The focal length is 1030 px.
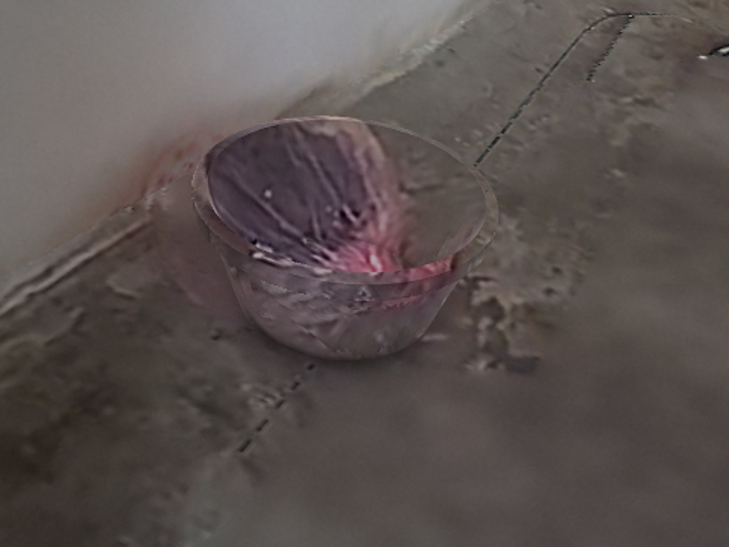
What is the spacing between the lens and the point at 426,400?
0.592 m

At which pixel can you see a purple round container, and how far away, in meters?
(330,193), 0.688 meters

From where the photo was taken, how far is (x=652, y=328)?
26.16 inches

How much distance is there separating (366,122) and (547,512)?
0.923 ft

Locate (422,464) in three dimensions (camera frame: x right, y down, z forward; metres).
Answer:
(0.031, 0.103, 0.553)

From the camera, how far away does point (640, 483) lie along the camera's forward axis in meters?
0.556

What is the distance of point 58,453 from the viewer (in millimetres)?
535

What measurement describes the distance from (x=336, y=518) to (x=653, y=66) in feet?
2.112

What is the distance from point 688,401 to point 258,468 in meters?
0.262

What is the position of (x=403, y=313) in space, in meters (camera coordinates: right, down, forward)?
(0.022, 0.023, 0.581)

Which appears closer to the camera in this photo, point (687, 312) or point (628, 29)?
point (687, 312)

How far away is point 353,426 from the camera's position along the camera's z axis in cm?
57.0

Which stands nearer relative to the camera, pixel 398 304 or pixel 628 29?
pixel 398 304

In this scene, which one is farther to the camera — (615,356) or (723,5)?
(723,5)

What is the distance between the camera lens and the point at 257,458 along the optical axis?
0.545 m

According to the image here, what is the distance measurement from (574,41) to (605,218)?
0.315 metres

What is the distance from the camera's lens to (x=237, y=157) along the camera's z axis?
642mm

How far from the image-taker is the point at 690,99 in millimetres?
939
